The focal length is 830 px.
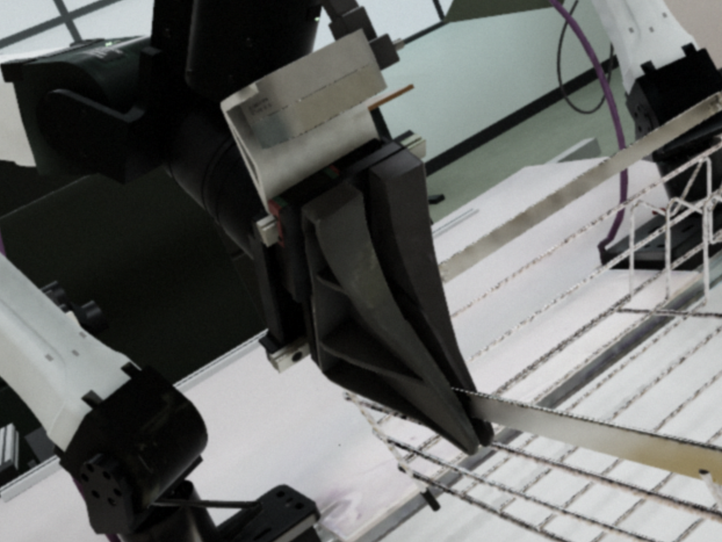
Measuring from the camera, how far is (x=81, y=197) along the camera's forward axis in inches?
65.29

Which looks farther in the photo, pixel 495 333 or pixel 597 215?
pixel 597 215

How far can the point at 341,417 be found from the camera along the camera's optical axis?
2.612ft

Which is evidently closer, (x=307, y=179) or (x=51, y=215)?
(x=307, y=179)

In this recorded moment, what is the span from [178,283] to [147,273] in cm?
7.0

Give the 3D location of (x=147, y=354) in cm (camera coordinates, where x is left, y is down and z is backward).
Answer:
(45.4, 17.8, -172.9)

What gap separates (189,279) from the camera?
5.815 ft

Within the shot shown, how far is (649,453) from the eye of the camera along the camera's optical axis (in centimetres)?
25.7

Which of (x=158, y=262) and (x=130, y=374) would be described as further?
(x=158, y=262)

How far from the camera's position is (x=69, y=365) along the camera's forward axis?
0.530 meters

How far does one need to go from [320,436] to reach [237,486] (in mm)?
90

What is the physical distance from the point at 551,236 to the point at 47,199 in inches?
41.50

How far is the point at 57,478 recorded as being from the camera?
0.974m

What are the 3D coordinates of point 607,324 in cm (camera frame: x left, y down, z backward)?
(-21.8, 4.8, -74.6)

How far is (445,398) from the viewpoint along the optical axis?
1.113 feet

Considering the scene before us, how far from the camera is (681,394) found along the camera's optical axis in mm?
604

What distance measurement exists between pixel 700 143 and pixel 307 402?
467 millimetres
